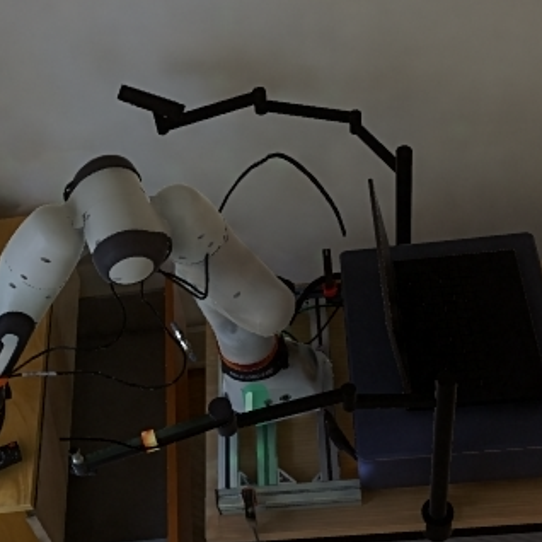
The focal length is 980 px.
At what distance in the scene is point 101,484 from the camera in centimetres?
242.5

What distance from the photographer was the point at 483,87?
7.585 ft

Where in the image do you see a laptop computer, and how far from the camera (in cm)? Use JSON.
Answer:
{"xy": [461, 300], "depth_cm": 191.0}

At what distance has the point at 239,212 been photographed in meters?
2.56

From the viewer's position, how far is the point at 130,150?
2.38 metres

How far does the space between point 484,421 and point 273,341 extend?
41.6 centimetres

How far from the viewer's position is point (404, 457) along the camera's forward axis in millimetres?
1750

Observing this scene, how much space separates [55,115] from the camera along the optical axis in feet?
7.47

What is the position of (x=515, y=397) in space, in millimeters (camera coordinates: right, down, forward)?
(435, 228, 1762)

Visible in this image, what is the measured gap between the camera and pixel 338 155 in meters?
2.44

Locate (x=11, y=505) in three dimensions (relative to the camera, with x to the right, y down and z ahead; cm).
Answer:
(-51.2, 46.2, 189.2)

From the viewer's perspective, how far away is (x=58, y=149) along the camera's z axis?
7.726 feet

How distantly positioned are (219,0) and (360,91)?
0.41 meters
